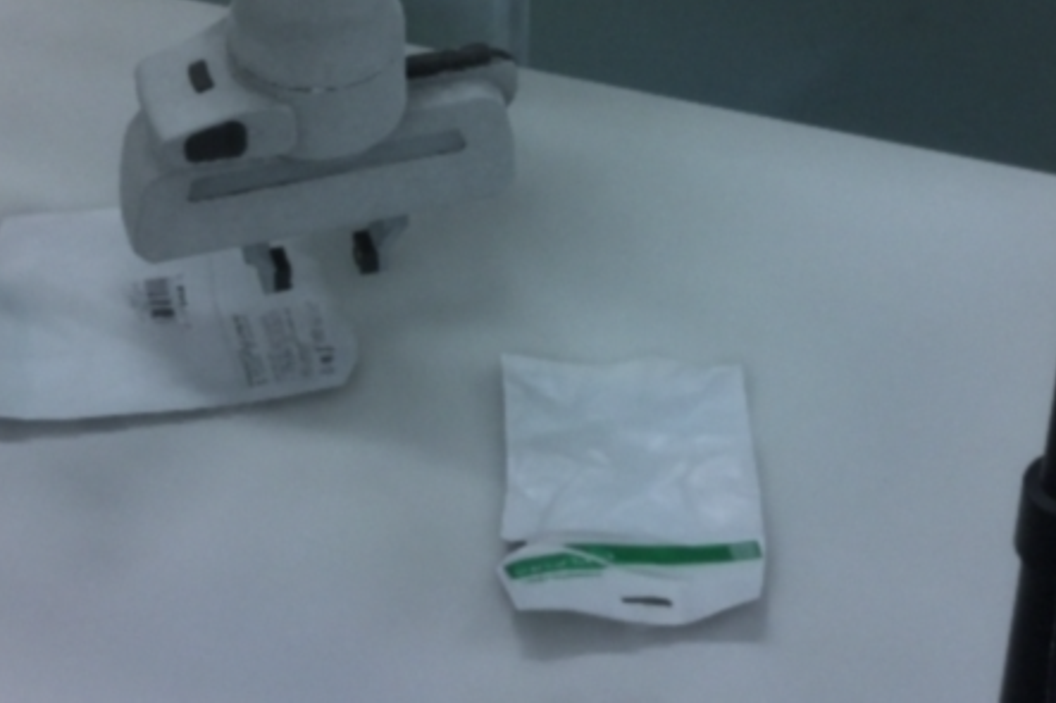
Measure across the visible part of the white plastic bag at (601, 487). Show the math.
Actual size ≈ 12.5 cm
Endpoints: (507, 485), (759, 491)
Size in pixels = √((759 − 507)² + (491 − 485)²) = 252 px
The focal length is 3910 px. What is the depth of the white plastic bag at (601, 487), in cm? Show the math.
Distance = focal length × actual size / size in pixels = 3910 × 12.5 / 252 = 193.9 cm
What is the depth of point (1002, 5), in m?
3.387
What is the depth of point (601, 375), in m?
2.000
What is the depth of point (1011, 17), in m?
3.375
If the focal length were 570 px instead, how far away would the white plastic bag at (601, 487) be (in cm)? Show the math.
Distance = focal length × actual size / size in pixels = 570 × 12.5 / 252 = 28.3 cm
